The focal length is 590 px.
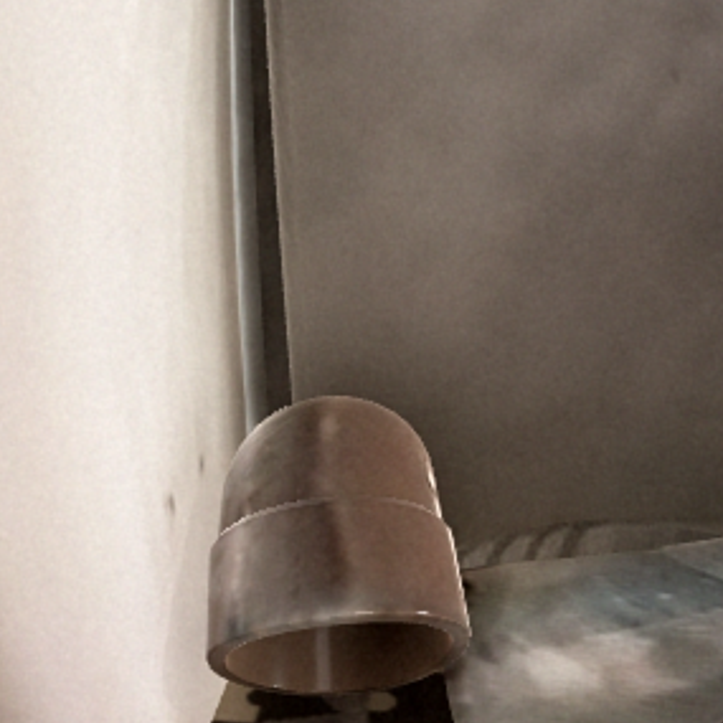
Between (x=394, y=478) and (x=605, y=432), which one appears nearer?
(x=394, y=478)

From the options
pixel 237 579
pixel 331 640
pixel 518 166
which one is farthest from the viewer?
pixel 518 166

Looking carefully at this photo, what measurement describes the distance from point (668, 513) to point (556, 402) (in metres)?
0.043

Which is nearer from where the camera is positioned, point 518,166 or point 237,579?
point 237,579

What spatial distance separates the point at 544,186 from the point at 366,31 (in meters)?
0.056

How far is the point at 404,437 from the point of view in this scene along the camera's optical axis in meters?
0.085

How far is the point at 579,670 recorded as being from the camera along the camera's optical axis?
0.079 metres

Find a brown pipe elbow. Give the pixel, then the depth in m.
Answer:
(323, 488), 0.073 m

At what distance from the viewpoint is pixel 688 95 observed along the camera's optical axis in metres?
0.128

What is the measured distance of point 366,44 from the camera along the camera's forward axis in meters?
0.128

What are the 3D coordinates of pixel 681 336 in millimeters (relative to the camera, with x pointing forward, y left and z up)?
(131, -78, 9)

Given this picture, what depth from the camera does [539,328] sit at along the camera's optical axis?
0.131 m

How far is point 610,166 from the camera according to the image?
12.9cm

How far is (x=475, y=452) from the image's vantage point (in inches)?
5.20

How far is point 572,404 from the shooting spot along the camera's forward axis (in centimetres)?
13.1

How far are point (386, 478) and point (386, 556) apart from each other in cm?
1.3

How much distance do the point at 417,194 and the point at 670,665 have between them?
10.7 centimetres

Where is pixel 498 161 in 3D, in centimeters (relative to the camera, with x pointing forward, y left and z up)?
(12.9, -3.2, 4.7)
